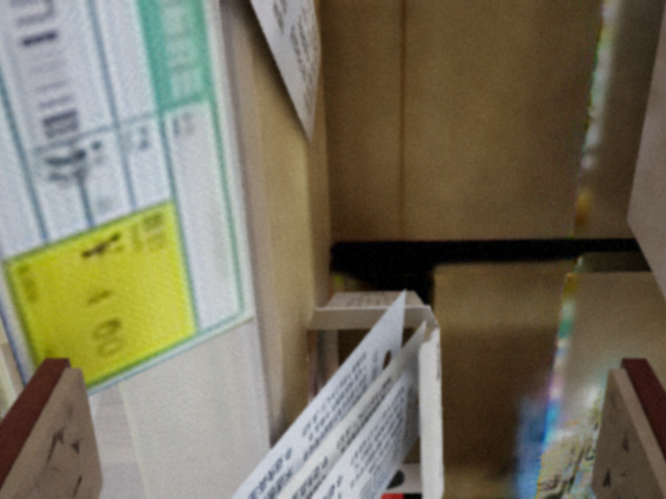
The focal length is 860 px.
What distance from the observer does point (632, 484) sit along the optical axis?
0.109 metres

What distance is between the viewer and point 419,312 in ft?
0.860

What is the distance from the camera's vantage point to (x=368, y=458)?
0.217 meters

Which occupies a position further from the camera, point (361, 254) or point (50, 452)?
point (361, 254)

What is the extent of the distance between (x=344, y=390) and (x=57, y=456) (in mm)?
106

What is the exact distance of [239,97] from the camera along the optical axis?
0.467 feet

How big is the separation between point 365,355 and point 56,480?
0.381 feet

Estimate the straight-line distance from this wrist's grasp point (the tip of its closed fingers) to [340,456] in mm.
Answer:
83

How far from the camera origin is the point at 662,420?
109 mm

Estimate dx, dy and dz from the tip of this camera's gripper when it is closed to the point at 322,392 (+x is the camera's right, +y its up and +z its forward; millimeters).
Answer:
(-4, -7, 70)

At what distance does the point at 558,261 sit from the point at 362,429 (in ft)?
1.057

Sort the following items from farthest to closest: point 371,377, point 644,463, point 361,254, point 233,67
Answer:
point 361,254 → point 371,377 → point 233,67 → point 644,463

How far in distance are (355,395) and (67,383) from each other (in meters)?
0.108

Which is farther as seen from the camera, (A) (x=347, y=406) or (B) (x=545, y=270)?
(B) (x=545, y=270)

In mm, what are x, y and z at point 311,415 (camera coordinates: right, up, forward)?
(-5, -37, 193)

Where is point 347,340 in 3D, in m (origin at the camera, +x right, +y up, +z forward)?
(0.008, -0.050, 0.473)

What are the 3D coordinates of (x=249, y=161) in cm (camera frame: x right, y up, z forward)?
(-1.5, 1.5, 15.1)

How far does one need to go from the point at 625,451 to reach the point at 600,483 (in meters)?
0.014

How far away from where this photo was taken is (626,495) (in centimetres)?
11.1

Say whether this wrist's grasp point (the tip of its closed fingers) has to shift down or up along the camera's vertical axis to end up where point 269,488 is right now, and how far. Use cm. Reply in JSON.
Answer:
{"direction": "down", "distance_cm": 2.3}

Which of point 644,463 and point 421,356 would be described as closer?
point 644,463

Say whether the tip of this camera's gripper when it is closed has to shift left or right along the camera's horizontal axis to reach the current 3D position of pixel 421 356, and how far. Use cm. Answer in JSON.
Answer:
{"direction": "right", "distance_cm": 2.2}

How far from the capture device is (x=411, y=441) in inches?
10.28

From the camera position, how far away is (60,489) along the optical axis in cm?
11.5

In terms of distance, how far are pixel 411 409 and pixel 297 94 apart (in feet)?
0.321

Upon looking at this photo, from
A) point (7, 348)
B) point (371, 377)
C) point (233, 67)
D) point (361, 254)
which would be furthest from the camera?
point (361, 254)

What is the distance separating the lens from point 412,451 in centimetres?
33.3
